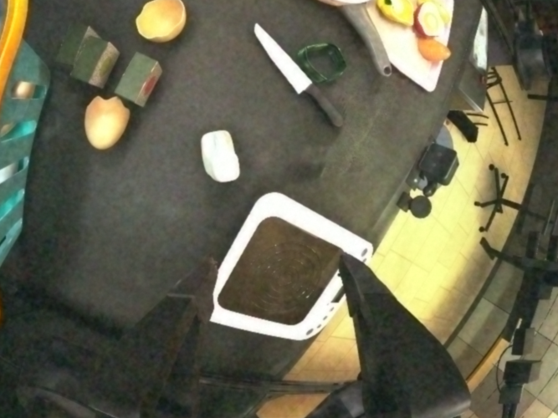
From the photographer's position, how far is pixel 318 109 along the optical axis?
0.806 ft

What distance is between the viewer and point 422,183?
73.5cm

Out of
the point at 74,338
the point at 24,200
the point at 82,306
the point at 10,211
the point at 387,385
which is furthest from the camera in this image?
the point at 82,306

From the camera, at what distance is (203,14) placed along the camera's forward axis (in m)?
0.183

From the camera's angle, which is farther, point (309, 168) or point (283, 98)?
point (309, 168)

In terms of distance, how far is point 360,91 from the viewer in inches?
10.19

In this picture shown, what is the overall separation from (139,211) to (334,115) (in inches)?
8.54

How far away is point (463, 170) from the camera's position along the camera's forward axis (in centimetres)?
151.6

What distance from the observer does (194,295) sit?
0.090m

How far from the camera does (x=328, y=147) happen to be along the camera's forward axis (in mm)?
267

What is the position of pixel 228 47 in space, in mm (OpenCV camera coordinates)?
(-48, -151, 202)

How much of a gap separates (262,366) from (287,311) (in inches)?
5.79

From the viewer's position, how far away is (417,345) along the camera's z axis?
6.3 cm

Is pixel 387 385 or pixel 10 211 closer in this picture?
pixel 387 385

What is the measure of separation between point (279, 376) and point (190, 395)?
0.354 m

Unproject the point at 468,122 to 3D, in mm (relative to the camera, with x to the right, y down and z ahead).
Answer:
(1248, -565, 1281)

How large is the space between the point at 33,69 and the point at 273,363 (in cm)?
45.4
